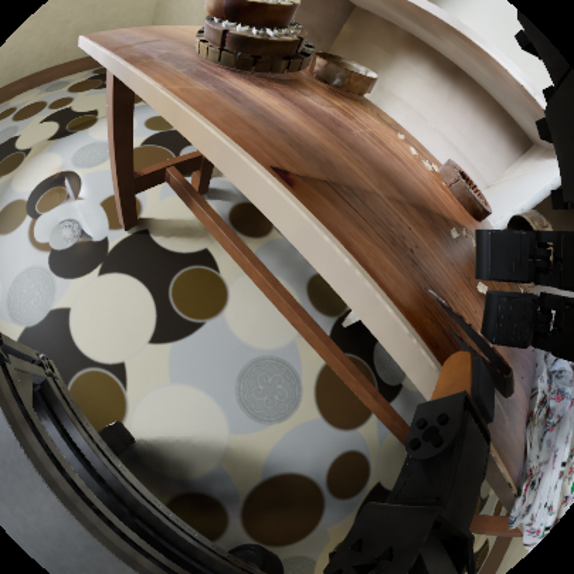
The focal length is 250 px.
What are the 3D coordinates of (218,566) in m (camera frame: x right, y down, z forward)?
(-0.055, 0.243, 0.115)

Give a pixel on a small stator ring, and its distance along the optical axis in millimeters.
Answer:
[452, 180], 240 millimeters

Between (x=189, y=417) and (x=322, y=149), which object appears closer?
(x=322, y=149)

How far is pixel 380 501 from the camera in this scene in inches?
18.74

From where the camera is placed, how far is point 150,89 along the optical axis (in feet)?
0.41

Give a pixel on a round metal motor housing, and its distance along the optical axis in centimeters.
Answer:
(364, 81), 23.9 centimeters

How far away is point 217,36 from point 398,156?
0.21 meters

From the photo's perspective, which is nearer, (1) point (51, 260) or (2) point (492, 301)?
(2) point (492, 301)

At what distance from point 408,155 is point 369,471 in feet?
2.25

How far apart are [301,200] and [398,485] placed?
122 millimetres

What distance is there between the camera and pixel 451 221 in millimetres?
197

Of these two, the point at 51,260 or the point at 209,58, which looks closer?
the point at 209,58

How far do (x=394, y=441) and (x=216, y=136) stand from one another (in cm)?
76.9

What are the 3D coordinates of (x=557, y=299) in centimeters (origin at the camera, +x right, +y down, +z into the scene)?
(12.0, 0.6, 6.6)

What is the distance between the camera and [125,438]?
0.878 feet

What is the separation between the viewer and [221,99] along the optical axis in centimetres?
13.7

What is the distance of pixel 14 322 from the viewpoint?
32.0 cm

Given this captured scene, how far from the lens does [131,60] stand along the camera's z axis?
0.436ft

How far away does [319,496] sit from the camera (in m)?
0.44
